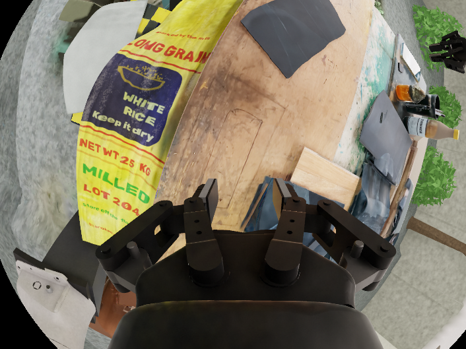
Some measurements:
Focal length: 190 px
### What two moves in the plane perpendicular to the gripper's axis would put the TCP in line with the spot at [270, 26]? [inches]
right by 1.6, up by 8.2

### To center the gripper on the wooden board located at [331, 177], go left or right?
right

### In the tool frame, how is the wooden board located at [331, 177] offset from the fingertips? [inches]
right by 7.0, down by 2.8, forward by 7.9

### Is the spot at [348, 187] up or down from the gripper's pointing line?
down

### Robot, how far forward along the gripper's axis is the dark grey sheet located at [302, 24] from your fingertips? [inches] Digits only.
7.5

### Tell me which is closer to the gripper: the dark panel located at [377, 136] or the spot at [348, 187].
spot at [348, 187]

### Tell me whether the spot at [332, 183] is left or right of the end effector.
right

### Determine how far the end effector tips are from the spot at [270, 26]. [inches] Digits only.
10.6

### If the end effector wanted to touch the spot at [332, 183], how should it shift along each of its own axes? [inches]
right by 7.2, down by 3.4, forward by 8.0

